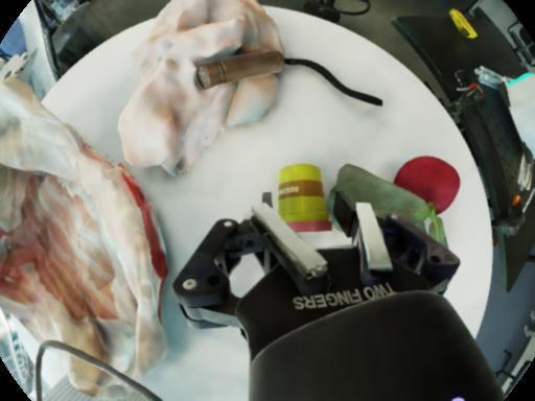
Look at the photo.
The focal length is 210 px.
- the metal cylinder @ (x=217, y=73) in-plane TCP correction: 0.070 m left; 0.104 m up
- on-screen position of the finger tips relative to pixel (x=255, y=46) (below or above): below
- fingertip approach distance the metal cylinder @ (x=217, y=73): 0.032 m
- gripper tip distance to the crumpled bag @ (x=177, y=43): 0.173 m
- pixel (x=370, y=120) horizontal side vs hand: right
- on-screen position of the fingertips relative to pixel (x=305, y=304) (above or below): above
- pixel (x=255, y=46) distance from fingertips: 0.163 m
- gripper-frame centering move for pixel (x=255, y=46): 0.040 m left; 0.140 m up
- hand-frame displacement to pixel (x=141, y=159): 0.140 m left; 0.036 m up; 0.011 m forward
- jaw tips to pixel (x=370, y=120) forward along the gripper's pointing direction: 0.074 m
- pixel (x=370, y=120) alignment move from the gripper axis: 0.090 m right; 0.065 m up
